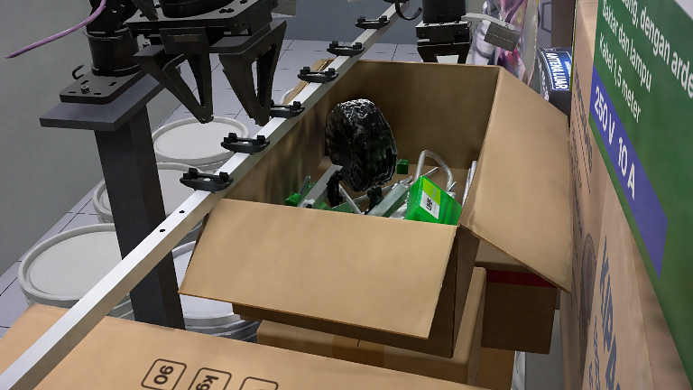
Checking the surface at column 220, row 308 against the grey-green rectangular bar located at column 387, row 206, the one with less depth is the grey-green rectangular bar located at column 387, row 206.
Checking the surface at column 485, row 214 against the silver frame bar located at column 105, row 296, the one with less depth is the silver frame bar located at column 105, row 296.
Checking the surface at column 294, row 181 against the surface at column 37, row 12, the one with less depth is the surface at column 294, row 181.
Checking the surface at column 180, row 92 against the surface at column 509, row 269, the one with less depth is the surface at column 180, row 92.
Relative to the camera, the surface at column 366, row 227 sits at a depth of 0.58 m.
